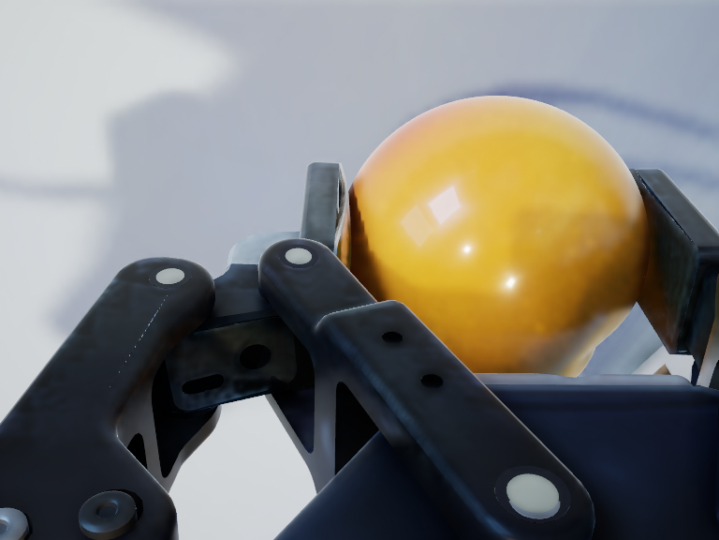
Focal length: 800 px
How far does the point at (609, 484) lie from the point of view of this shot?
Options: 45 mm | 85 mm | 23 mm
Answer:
85 mm
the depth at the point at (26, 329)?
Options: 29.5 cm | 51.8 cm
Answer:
29.5 cm
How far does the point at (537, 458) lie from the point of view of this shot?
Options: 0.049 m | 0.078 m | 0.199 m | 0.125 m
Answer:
0.078 m
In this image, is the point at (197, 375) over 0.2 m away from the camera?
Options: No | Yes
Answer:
No
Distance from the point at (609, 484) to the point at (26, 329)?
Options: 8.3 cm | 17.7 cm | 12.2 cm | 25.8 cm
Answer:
25.8 cm
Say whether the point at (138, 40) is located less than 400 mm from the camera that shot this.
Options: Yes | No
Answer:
Yes
